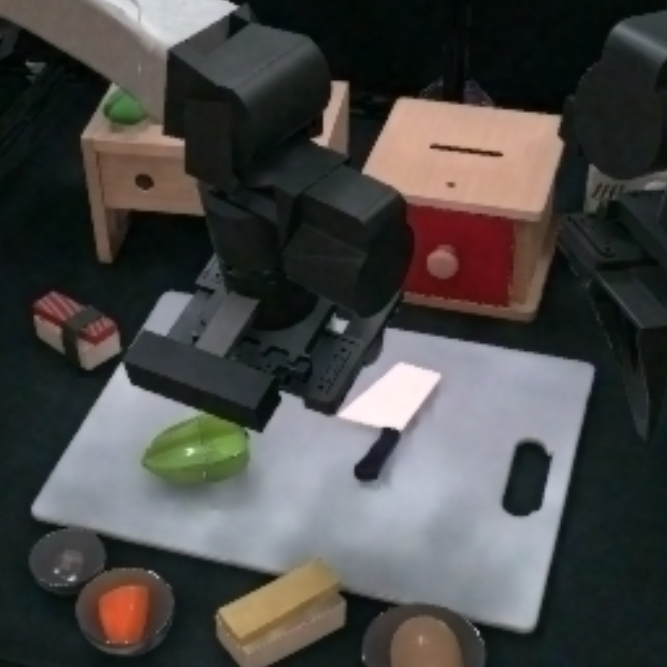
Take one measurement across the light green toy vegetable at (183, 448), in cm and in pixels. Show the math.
Real size: about 7.4 cm
Opposite edges: (145, 448), (249, 448)
Apparent size = 249 - 145 = 104 px
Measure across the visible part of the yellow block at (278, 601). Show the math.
Real size: about 8.0 cm
Opposite edges: (226, 630), (333, 572)
Apparent size = sqrt((333 - 226)^2 + (630 - 572)^2) = 122 px
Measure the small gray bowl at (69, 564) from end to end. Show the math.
Real size: about 5.0 cm
Opposite edges: (29, 561), (103, 561)
Apparent size = 103 - 29 = 74 px
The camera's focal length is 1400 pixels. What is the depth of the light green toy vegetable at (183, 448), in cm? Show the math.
Depth = focal length * real size / apparent size = 1400 * 7.4 / 104 = 99.6 cm
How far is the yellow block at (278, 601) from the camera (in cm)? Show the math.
Depth = focal length * real size / apparent size = 1400 * 8.0 / 122 = 91.8 cm
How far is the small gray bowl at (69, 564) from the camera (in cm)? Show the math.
Depth = focal length * real size / apparent size = 1400 * 5.0 / 74 = 94.6 cm
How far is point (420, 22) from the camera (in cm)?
135.3
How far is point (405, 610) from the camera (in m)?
0.876
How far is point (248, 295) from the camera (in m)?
0.833
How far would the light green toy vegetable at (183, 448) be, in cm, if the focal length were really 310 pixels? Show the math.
Depth = focal length * real size / apparent size = 310 * 7.4 / 104 = 22.1 cm
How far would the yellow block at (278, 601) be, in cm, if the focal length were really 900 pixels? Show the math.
Depth = focal length * real size / apparent size = 900 * 8.0 / 122 = 59.0 cm
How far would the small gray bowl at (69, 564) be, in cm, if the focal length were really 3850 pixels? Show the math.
Depth = focal length * real size / apparent size = 3850 * 5.0 / 74 = 260.1 cm
